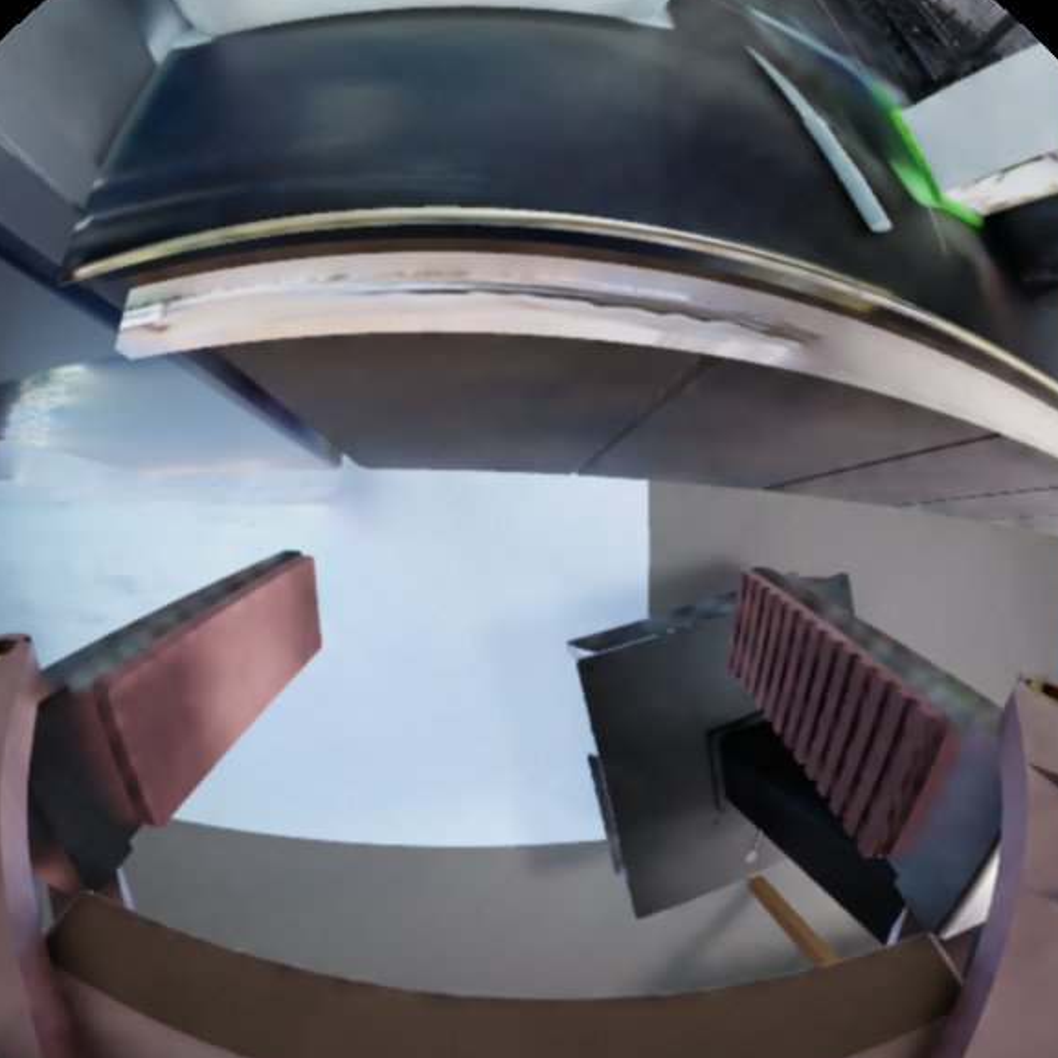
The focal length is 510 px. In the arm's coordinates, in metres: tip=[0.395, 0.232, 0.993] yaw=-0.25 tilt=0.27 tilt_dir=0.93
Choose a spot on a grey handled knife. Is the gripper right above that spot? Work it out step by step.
Grey handled knife: at (877, 221)
Spot straight below the gripper: (482, 563)
Error right in the picture ≈ 0.232 m
Error up in the picture ≈ 0.237 m
Picture right, in the arm's axes = (cos(yaw), sin(yaw)) = (cos(-0.25), sin(-0.25)) = (0.969, -0.247)
Picture up, in the arm's axes = (-sin(yaw), cos(yaw)) = (0.247, 0.969)
Move = error right × picture right + error up × picture up = 0.232 × (0.969, -0.247) + 0.237 × (0.247, 0.969) = (0.283, 0.172) m
Target = tip + move = (0.395, 0.232) + (0.283, 0.172) = (0.678, 0.404) m
Distance to move = √(0.283² + 0.172²) = 0.331 m
Lined up (within 0.02 m)? 0.331 ≥ 0.02, so no
